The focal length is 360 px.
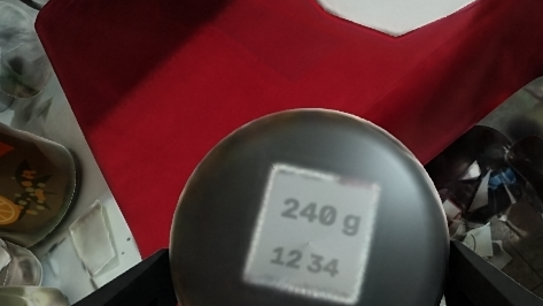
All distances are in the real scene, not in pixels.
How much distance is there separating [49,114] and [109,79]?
29.5cm

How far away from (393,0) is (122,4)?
0.913 feet

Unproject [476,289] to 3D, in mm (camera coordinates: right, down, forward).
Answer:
(52, 34, 77)

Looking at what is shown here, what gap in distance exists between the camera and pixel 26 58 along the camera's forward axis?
61.1cm

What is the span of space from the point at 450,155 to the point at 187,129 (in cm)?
79.8

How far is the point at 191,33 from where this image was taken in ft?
1.177

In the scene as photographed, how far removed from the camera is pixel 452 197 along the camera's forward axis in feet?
2.727

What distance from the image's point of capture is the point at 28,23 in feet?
2.047

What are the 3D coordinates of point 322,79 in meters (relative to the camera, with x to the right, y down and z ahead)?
(0.042, -0.049, 0.273)

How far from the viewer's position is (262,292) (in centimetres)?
9.9

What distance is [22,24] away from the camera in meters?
0.621

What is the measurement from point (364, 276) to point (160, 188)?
237 millimetres

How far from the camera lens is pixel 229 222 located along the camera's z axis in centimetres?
10.7

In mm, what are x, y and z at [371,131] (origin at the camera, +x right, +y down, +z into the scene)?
(32, -5, 109)

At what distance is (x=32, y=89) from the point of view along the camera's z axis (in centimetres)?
60.4

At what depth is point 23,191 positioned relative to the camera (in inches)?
18.45
